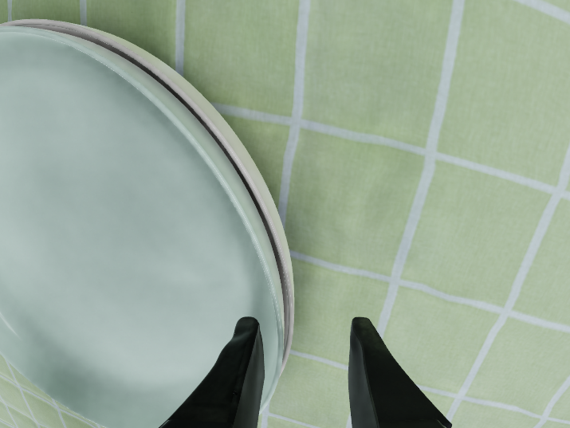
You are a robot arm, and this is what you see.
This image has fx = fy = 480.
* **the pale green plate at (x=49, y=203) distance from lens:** 17.1 cm.
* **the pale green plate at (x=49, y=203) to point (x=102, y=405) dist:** 10.8 cm.
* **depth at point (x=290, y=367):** 19.2 cm.
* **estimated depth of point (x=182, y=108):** 12.1 cm.
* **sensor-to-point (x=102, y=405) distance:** 21.4 cm.
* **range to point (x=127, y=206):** 15.8 cm.
